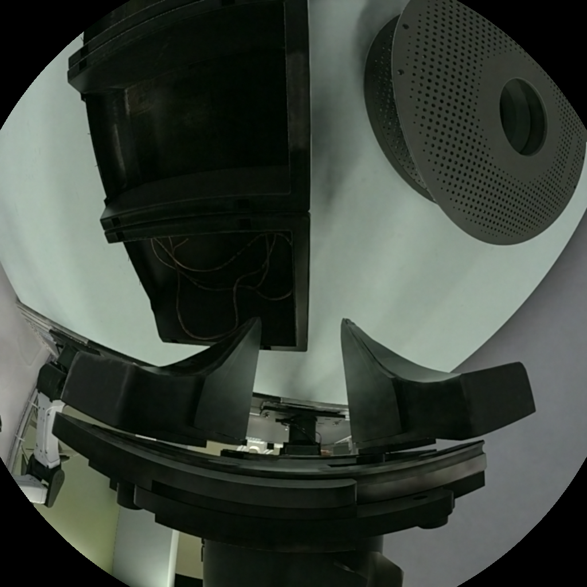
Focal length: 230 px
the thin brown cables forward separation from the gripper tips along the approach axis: 7.8 cm
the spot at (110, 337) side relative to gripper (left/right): Left
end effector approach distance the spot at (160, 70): 11.0 cm
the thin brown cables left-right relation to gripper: Left
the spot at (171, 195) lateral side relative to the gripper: Left
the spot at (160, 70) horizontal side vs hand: Left
